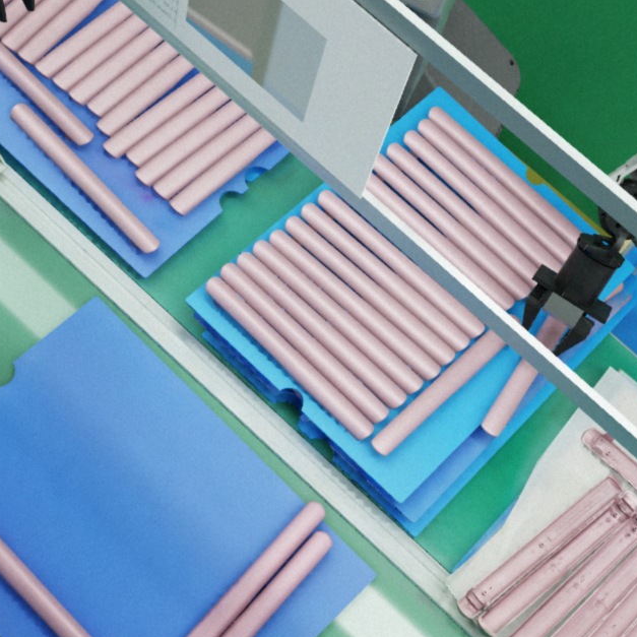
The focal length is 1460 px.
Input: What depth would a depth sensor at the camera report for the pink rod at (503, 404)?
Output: around 1.79 m
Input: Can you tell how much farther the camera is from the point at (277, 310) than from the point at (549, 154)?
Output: around 0.69 m
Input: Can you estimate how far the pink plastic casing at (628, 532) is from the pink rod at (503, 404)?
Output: around 0.22 m
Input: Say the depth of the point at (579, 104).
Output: around 3.03 m
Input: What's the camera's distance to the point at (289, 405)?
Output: around 1.82 m
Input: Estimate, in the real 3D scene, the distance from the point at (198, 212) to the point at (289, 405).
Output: around 0.28 m
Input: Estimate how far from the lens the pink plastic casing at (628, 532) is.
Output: around 1.80 m
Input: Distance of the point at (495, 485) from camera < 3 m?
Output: yep
